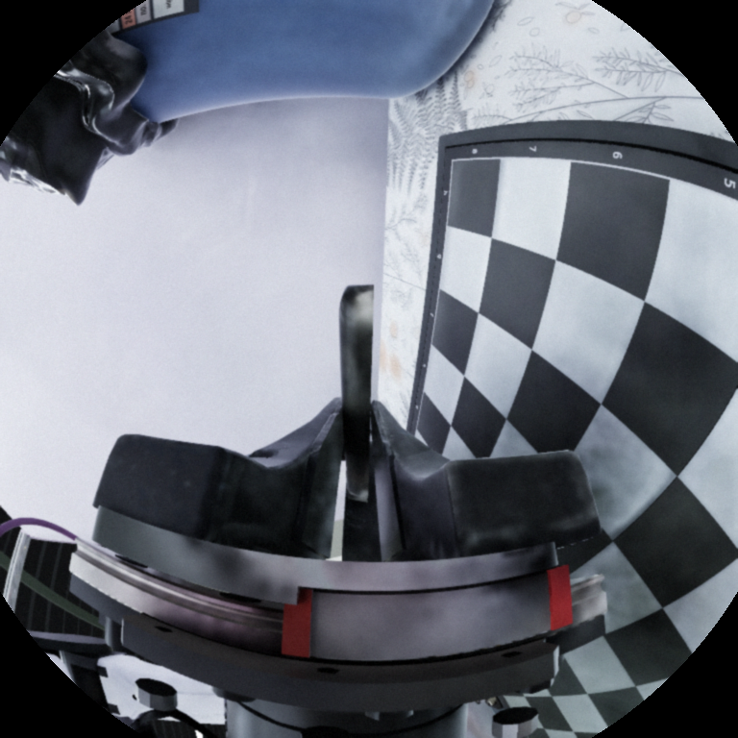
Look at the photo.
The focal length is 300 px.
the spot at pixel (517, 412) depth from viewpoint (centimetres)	11.4
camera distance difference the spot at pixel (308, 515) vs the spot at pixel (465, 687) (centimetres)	5.1
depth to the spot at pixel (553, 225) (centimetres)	7.9
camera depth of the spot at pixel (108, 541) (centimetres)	2.2
